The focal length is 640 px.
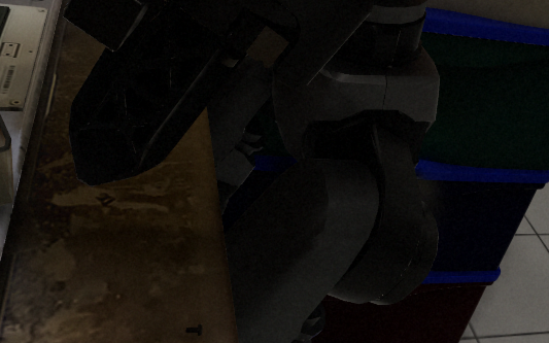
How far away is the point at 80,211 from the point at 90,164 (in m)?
0.069

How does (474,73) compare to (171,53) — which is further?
(474,73)

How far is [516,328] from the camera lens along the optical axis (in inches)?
50.64

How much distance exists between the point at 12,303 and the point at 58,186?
2.43 inches

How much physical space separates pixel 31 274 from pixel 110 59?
97 mm

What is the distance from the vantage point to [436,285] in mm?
1062

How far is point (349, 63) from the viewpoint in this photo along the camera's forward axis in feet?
1.518

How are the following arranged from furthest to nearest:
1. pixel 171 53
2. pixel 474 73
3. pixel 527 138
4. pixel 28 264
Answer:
pixel 527 138 > pixel 474 73 > pixel 28 264 > pixel 171 53

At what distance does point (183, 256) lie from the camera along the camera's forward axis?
9.74 inches

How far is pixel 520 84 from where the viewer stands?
0.838 m

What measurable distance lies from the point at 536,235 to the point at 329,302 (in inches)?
28.57

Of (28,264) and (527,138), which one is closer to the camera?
(28,264)

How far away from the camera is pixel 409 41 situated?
0.466 m

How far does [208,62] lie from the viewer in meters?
0.162

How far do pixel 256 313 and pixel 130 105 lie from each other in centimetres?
28.3

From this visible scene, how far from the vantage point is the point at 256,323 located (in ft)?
1.428

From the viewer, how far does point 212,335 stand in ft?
0.719

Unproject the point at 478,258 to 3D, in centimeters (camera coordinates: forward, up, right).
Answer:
(104.5, -14.6, 34.4)

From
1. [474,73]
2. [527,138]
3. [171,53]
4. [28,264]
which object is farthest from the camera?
[527,138]

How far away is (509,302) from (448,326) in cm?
26.5

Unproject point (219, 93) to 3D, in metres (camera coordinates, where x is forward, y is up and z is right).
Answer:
(0.603, 0.071, -0.048)

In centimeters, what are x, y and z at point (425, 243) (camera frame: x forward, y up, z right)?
(44.5, -5.1, 10.7)
